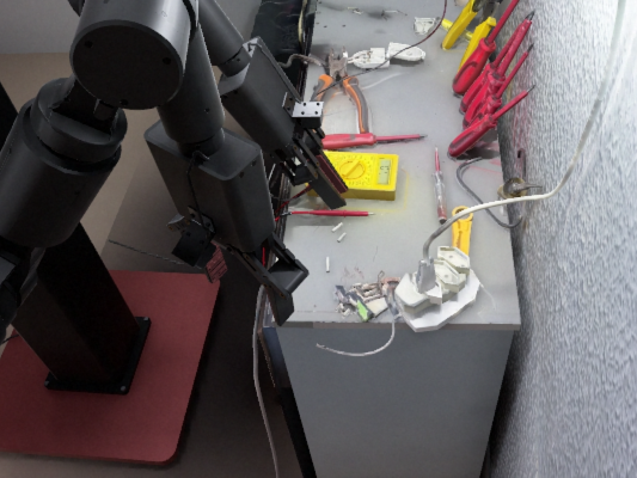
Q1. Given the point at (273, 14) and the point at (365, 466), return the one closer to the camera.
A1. point at (365, 466)

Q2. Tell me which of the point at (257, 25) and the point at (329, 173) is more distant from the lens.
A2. point at (257, 25)

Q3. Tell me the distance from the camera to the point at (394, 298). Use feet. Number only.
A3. 2.7

